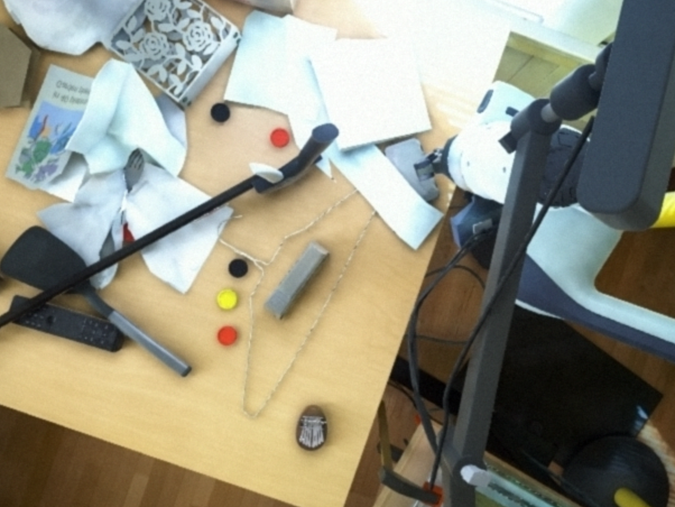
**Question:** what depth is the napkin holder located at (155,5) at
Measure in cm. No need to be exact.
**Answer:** About 76 cm

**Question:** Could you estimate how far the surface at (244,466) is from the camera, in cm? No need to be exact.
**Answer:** About 80 cm

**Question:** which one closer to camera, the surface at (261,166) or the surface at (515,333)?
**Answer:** The surface at (261,166)

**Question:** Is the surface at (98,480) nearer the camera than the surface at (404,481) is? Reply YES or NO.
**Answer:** NO

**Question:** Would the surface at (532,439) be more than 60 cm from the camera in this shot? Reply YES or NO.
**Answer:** YES

